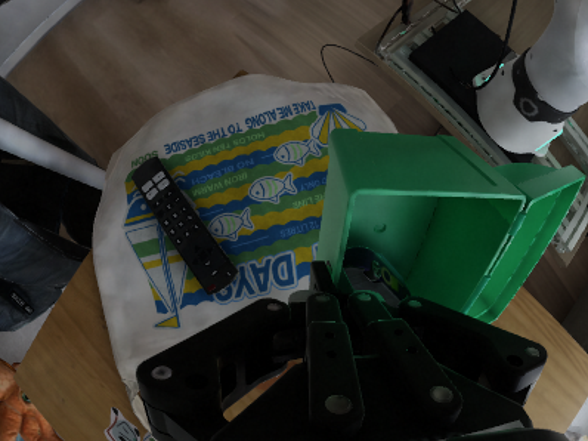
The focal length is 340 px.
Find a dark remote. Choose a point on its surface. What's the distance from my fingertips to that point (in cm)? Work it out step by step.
Where the fingertips would meet: at (323, 278), depth ≈ 16.8 cm
Dark remote: at (170, 207), depth ≈ 32.3 cm
Ahead = object depth - fingertip depth = 32.3 - 16.8 = 15.5 cm
Right of the fingertips ≈ -12.7 cm
Down from the fingertips ≈ -4.2 cm
Distance = √(ahead² + right² + down²) = √(15.5² + (-12.7)² + (-4.2)²) = 20.5 cm
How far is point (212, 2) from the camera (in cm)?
149.9
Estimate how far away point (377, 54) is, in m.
0.568
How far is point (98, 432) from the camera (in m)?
0.313
